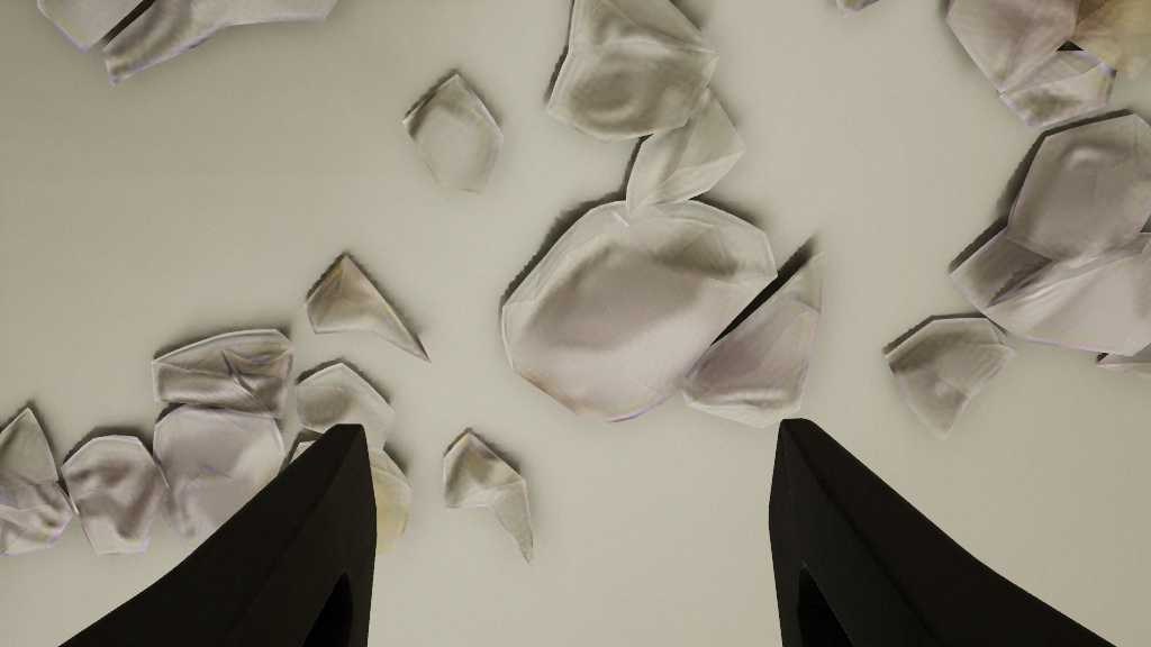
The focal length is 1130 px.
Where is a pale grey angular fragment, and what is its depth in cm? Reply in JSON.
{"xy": [1078, 197], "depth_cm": 21.2}
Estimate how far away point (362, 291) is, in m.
0.227
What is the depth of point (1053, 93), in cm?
20.5
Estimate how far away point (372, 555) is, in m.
0.115
